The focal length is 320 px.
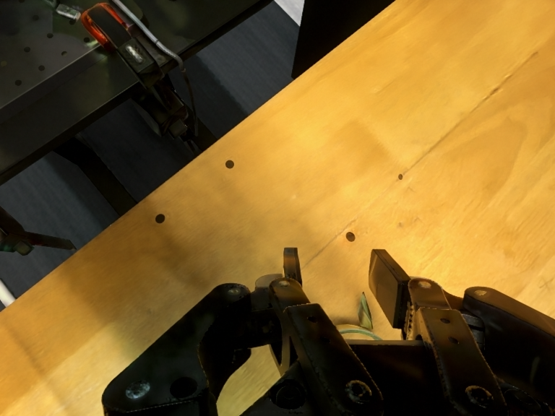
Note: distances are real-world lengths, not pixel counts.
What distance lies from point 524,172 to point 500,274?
0.106 meters

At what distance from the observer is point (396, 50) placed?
0.340 meters

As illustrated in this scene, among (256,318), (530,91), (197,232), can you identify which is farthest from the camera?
(530,91)

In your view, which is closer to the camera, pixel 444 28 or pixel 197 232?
pixel 197 232

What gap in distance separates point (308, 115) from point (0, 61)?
30.4 centimetres

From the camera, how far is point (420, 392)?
0.075 m

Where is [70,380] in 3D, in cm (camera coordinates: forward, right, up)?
(26.3, -16.8, -14.0)

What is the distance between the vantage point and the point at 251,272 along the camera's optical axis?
288mm

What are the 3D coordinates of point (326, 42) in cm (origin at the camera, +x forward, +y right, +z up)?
(100.0, 15.1, 51.3)

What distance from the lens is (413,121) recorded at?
1.069 ft

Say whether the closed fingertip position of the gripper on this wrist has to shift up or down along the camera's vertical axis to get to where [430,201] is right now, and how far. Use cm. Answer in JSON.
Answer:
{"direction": "up", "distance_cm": 3.5}

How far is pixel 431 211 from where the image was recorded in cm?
30.9

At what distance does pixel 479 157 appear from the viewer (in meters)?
0.323

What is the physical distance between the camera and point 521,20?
0.357m

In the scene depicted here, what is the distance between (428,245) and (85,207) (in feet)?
3.825

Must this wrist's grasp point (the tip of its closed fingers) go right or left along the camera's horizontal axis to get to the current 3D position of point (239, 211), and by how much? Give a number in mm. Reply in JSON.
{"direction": "left", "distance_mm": 63}

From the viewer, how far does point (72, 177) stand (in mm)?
1153

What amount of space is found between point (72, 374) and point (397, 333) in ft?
0.904

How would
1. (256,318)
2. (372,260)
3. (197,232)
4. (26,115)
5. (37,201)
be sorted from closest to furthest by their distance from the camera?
(256,318) → (372,260) → (197,232) → (26,115) → (37,201)

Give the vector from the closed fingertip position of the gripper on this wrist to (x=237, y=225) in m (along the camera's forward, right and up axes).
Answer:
(0.126, -0.065, 0.013)

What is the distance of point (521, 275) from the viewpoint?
30.3 centimetres

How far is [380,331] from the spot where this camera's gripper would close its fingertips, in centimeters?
15.4

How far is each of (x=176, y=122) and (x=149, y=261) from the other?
18.9 cm

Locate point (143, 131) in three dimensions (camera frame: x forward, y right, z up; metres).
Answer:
(1.201, -0.498, 0.283)

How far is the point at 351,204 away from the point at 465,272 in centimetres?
12.3

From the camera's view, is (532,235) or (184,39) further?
(184,39)
